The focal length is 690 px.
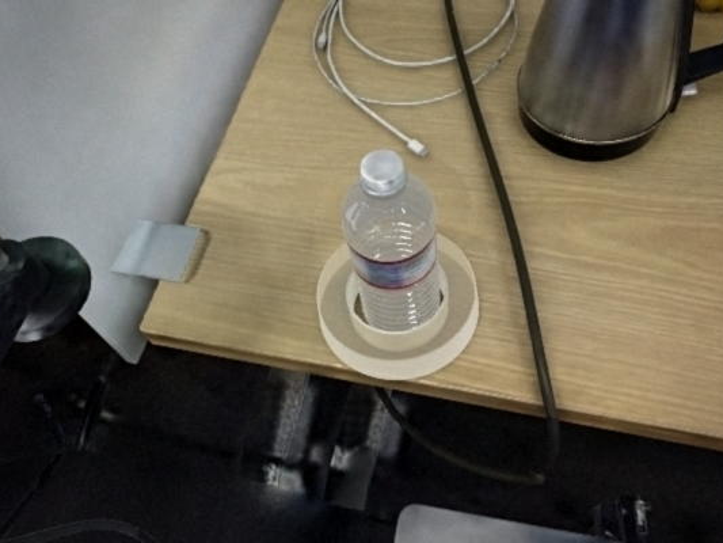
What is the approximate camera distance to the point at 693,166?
24.66 inches

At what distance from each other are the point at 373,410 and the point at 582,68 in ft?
2.840

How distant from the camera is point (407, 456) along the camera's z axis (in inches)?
50.83

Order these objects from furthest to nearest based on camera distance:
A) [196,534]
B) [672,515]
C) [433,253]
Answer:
[196,534] > [672,515] > [433,253]

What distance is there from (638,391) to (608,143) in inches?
8.71

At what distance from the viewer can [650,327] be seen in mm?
552

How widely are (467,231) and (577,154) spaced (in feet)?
0.413

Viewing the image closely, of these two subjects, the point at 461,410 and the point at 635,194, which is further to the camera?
the point at 461,410

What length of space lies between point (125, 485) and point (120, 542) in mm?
103

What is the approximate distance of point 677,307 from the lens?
0.559 metres

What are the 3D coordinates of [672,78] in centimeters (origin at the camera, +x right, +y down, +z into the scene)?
(26.5, -16.5, 58.9)

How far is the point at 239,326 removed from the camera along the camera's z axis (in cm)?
59.7

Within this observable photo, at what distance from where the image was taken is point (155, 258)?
0.639 m

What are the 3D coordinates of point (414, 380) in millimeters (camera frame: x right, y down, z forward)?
(42, 87, 554)

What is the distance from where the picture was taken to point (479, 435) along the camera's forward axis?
129.6cm

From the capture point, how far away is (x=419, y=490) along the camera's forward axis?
1257mm

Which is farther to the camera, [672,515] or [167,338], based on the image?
[672,515]
